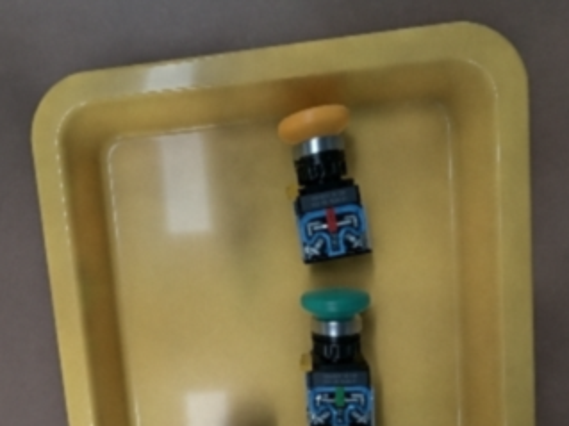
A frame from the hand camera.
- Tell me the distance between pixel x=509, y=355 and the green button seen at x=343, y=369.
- 0.087 metres
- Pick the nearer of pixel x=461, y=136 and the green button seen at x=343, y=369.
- the green button seen at x=343, y=369
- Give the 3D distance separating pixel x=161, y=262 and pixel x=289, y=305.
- 0.086 metres
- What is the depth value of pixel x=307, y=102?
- 0.228 metres
